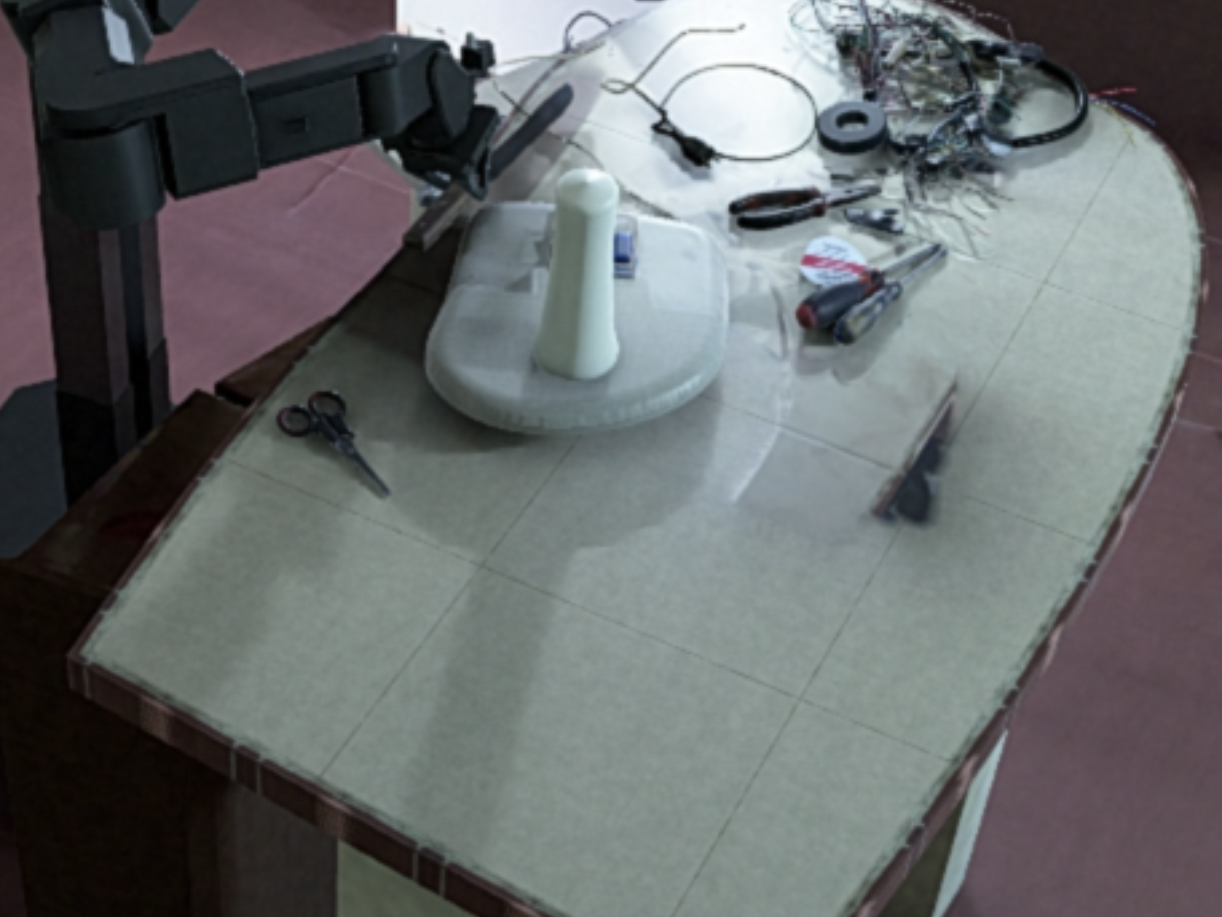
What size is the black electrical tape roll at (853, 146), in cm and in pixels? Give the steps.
Physical size ≈ 7.2 cm
Edges: (818, 127), (887, 127)
Size in the image = 887 − 818 = 69 px
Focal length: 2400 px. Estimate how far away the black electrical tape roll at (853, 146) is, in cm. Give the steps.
Depth = focal length × physical size ÷ size in the image = 2400 × 7.2 ÷ 69 = 250.4 cm
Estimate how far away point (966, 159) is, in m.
2.540
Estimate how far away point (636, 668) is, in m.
1.987
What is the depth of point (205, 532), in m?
2.073
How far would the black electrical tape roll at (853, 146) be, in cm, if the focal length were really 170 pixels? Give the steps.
Depth = focal length × physical size ÷ size in the image = 170 × 7.2 ÷ 69 = 17.7 cm
